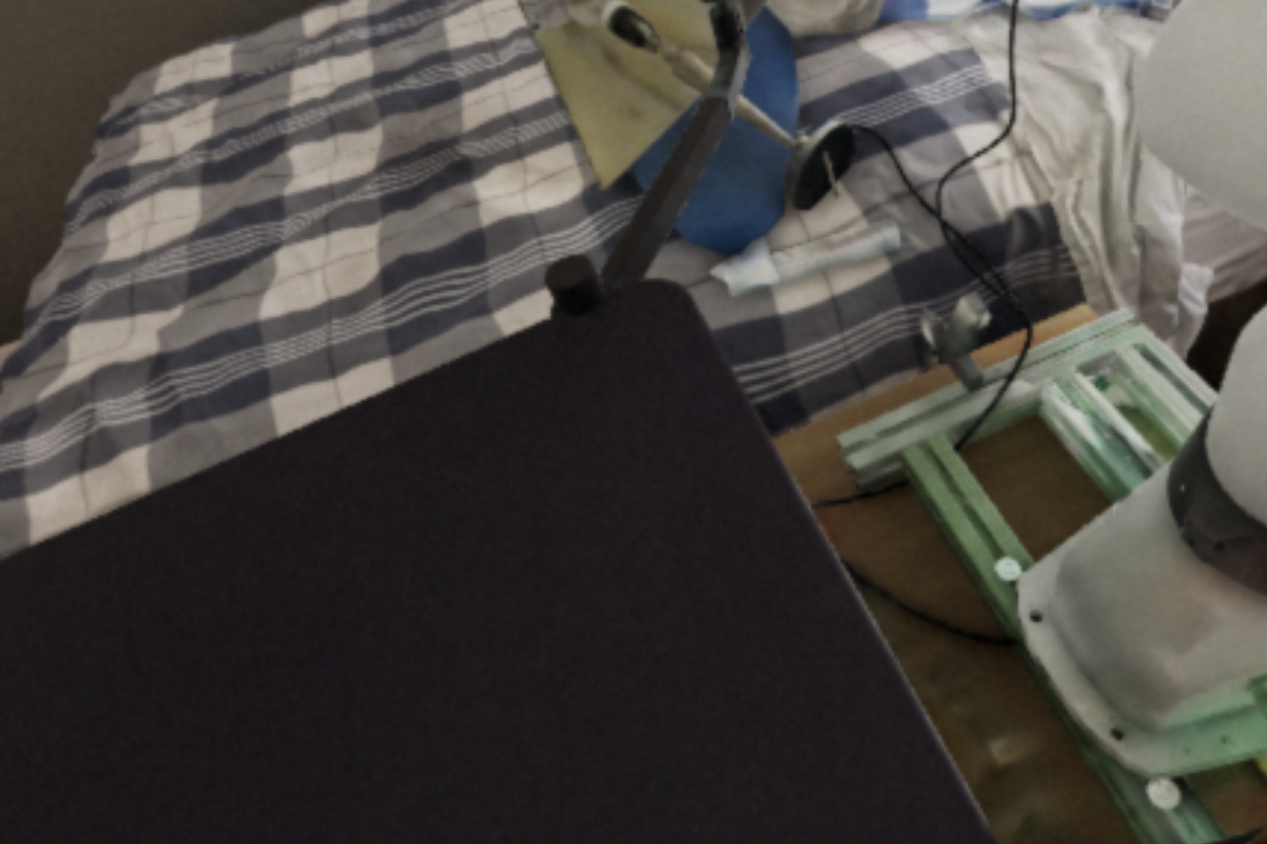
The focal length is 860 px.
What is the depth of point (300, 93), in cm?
158.0
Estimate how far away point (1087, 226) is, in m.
1.013
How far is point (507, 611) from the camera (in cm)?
40.7
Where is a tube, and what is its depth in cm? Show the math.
Position in the image: (830, 256)
Opposite edges: (716, 275), (896, 225)
Apparent span = sqrt((896 - 716)**2 + (275 - 225)**2) = 187 px
Actual span ~ 22.1 cm
Depth = focal length * actual span / apparent span = 860 * 22.1 / 187 = 101.6 cm
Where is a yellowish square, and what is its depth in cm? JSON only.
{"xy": [640, 25], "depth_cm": 103.9}
